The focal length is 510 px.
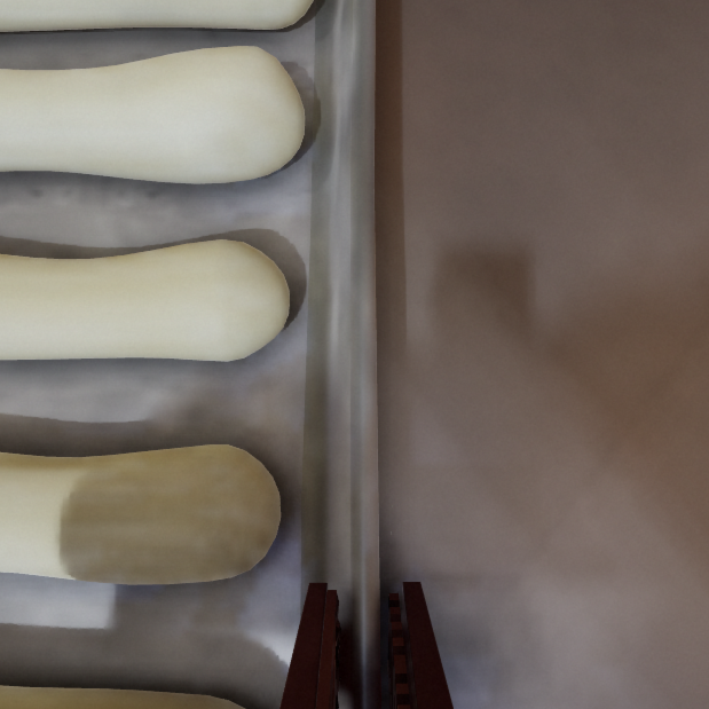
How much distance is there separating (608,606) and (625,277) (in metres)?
0.098

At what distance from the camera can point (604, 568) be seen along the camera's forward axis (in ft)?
0.454

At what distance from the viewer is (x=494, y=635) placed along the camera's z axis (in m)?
0.133

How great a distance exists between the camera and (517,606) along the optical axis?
135 millimetres

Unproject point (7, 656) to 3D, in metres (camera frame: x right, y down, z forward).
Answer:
(-0.082, 0.072, 0.119)

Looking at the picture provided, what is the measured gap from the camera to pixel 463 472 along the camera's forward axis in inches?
5.69

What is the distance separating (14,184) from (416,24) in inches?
5.56

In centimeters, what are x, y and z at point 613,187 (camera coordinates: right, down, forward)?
(8.5, -5.4, 16.9)

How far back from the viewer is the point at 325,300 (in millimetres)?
142

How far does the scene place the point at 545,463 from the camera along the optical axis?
0.146m

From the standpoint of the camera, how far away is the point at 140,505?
0.104 meters

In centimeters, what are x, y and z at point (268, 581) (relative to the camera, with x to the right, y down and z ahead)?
(-2.1, 5.7, 12.4)

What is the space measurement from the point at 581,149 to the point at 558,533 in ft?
0.407

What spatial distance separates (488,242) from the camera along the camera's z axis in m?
0.163

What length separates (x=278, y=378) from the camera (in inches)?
5.44
